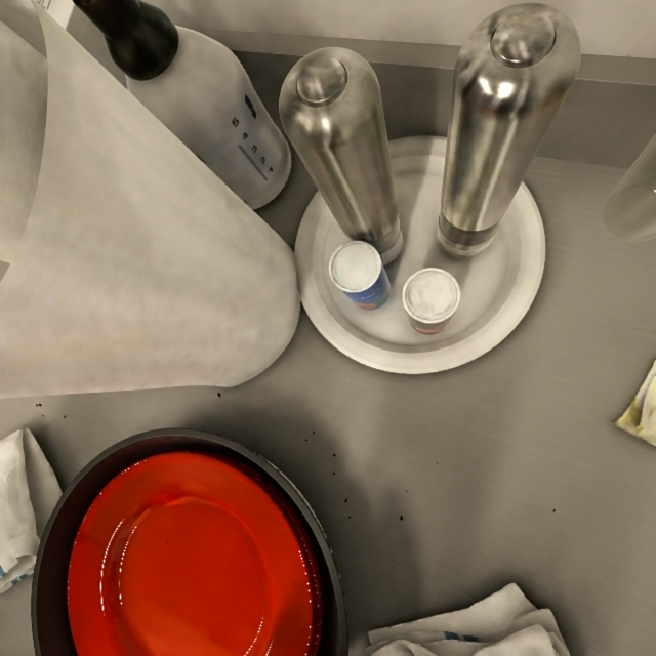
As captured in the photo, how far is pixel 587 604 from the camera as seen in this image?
1.008 feet

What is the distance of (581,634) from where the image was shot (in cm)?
30.6

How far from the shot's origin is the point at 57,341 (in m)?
0.158

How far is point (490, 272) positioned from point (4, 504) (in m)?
0.551

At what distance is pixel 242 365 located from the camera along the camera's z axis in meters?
0.329

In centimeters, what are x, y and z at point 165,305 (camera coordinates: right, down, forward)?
(-8.5, -1.2, 19.9)

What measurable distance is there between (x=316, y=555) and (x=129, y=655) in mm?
209

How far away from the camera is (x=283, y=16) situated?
12.08 inches

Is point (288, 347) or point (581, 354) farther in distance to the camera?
point (288, 347)

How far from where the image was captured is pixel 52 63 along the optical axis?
0.133 m

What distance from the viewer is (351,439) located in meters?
0.368

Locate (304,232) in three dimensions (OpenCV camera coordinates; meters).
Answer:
(-0.023, -0.097, 0.385)

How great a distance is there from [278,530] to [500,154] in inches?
13.11

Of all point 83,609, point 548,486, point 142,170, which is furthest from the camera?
point 83,609

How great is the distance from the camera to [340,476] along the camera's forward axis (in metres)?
0.366

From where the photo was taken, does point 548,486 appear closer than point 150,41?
No

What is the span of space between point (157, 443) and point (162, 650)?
7.75 inches
